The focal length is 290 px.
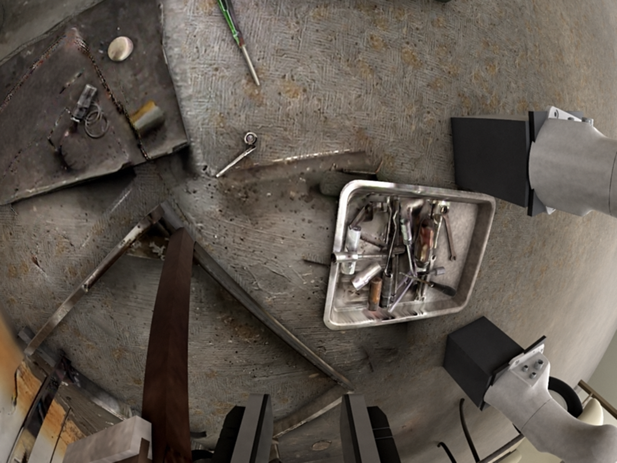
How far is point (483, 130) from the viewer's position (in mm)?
431

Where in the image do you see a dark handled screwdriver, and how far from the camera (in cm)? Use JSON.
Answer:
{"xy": [442, 288], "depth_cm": 61.3}

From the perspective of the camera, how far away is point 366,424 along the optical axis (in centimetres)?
7.4

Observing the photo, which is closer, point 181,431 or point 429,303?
point 181,431

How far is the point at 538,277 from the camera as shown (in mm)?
774

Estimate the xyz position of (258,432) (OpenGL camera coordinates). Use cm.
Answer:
(-1.5, -5.9, -7.1)

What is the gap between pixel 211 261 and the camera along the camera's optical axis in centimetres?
46.9

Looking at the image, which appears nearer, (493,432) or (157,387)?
(157,387)

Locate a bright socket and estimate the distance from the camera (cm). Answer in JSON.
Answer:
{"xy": [371, 271], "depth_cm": 54.4}

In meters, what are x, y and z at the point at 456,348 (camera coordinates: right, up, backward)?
(0.398, -0.315, -0.675)

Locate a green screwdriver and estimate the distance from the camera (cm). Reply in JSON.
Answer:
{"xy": [234, 25], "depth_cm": 35.7}

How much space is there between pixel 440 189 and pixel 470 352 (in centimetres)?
43.9

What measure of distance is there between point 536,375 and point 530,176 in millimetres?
500

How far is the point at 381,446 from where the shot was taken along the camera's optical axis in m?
0.069

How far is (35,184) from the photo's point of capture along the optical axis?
34.7 centimetres

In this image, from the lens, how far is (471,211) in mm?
592

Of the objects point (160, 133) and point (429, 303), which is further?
point (429, 303)

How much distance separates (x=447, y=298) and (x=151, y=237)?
658 mm

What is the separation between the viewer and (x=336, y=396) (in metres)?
0.642

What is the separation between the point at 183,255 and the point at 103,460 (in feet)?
0.903
